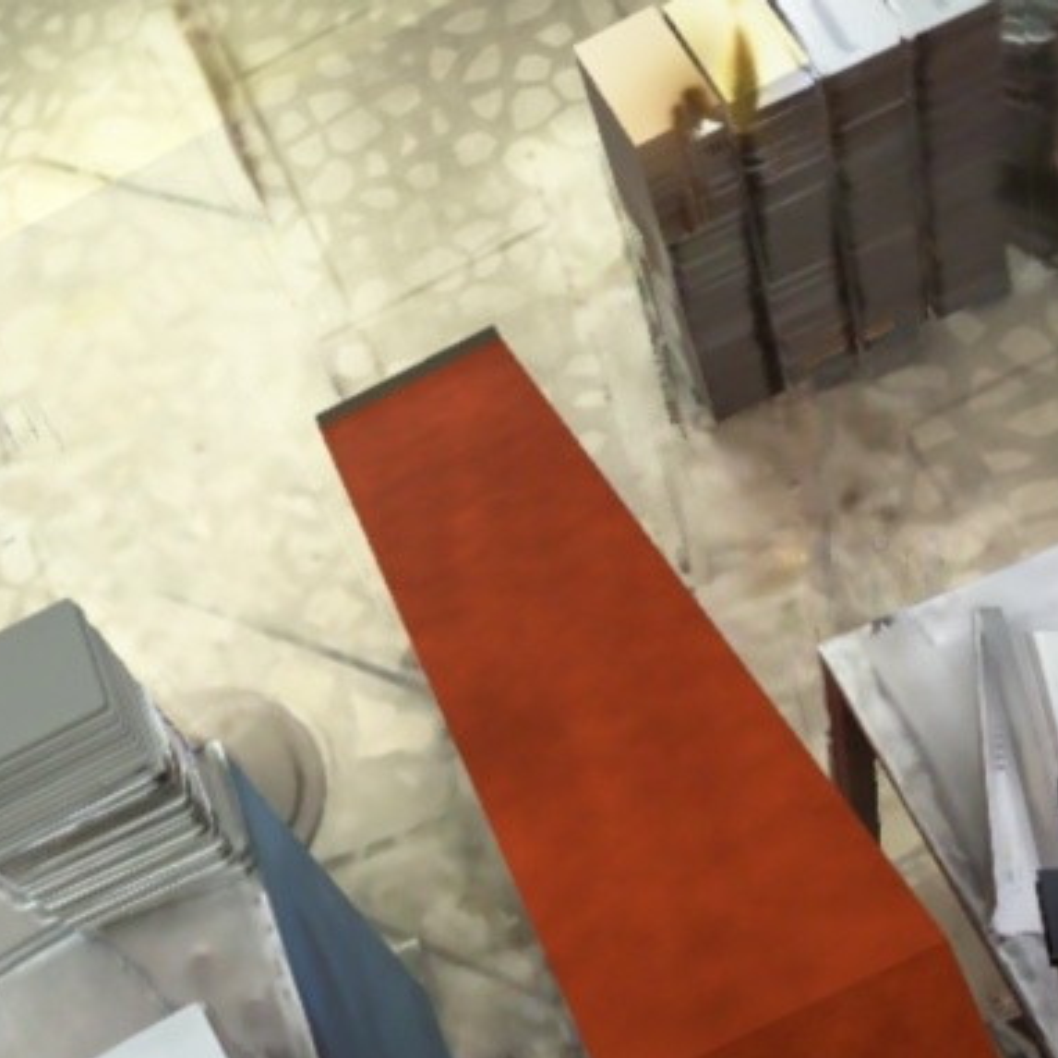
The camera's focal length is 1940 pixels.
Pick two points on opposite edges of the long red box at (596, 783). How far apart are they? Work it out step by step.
Actual size ≈ 26.3 cm
Opposite edges: (493, 828), (775, 707)
Size in the image = √((775 − 493)² + (828 − 707)²) = 307 px
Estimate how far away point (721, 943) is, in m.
1.44
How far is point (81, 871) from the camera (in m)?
1.73
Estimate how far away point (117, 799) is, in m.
1.65
